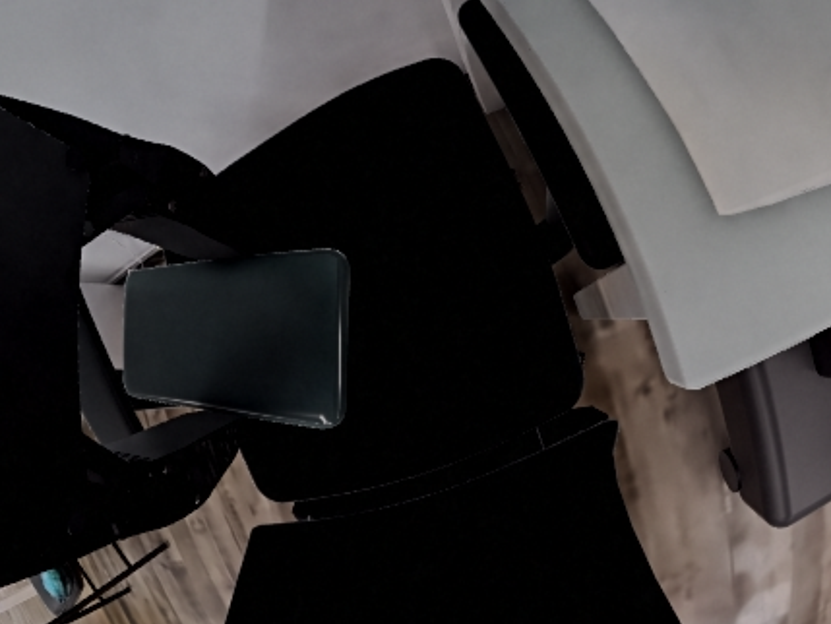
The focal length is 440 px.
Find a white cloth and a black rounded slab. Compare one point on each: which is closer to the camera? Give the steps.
White cloth: at (735, 30), depth ≈ 11.3 cm
Black rounded slab: at (237, 363), depth ≈ 16.2 cm
Compare the depths: 11.3 < 16.2
Closer to the camera: white cloth
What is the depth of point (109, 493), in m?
0.10
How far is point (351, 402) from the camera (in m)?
0.52
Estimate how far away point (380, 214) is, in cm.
48.8
